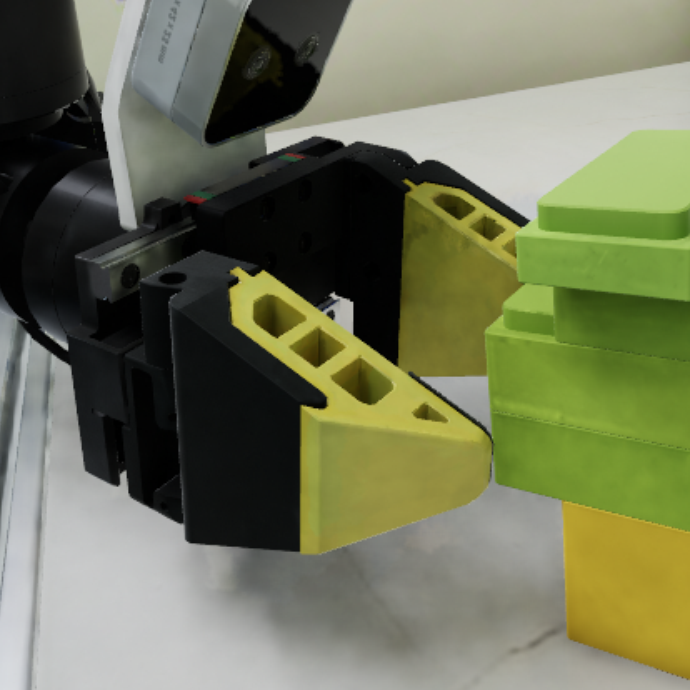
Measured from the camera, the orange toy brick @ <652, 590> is 202 millimeters away.
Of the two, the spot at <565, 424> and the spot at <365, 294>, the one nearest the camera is the spot at <565, 424>.
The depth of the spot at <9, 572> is 268 millimeters.
